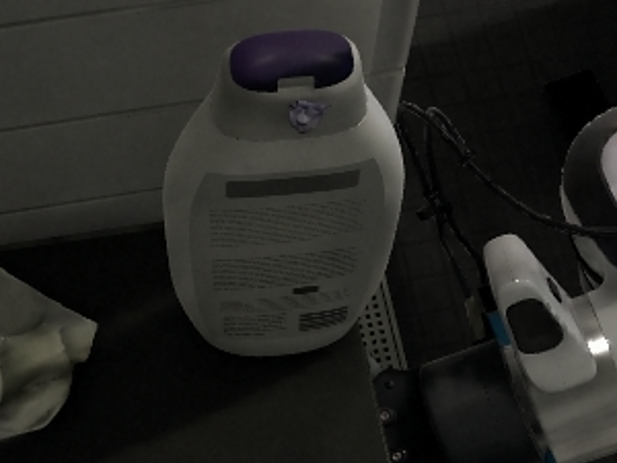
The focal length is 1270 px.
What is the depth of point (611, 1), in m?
1.88
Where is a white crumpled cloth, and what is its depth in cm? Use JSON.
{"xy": [33, 350], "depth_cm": 62.9}
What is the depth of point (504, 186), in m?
1.76
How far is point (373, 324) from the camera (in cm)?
166.7
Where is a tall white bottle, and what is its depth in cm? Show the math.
Pixel: (315, 186)
Opposite edges: (162, 192), (402, 192)
Apparent size = 402 - 162 = 240 px
True size ≈ 10.1 cm
Depth = focal length * true size / apparent size = 1270 * 10.1 / 240 = 53.4 cm
